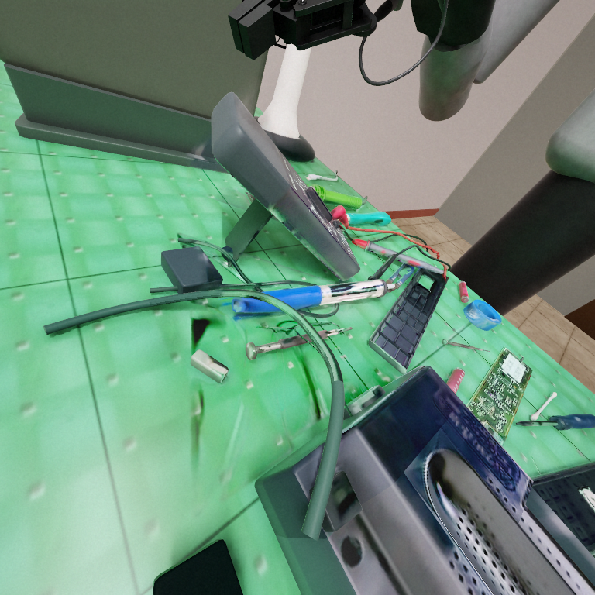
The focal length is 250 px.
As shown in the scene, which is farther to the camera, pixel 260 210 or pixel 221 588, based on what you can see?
pixel 260 210

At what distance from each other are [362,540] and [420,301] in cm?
27.0

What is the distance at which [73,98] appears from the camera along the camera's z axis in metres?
0.263

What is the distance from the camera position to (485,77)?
17.03 inches

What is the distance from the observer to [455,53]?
34.5 cm

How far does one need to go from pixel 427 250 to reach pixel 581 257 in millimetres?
199

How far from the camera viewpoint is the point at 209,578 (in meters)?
0.093

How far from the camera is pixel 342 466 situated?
0.349 ft

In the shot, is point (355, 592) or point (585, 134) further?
point (585, 134)

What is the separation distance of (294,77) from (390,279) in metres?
0.414

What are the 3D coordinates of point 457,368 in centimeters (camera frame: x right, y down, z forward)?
(15.8, 7.0, 24.8)

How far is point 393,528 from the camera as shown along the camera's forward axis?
0.095 m

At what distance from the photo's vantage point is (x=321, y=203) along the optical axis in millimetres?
241

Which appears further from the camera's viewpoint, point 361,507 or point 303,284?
point 303,284

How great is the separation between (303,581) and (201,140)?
1.391 ft

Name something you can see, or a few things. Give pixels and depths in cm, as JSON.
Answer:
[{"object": "black remote back case", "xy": [421, 307], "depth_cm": 30.7}, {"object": "black power adapter", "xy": [193, 267], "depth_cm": 21.0}, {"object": "thick dark cable", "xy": [335, 435], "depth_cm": 10.7}, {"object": "blue tape roll", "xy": [477, 315], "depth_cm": 31.9}, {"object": "dark grey multimeter", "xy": [307, 219], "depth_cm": 20.8}]

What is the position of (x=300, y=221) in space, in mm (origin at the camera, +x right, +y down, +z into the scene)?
(2, -63, 208)

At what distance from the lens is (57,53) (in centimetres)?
23.7
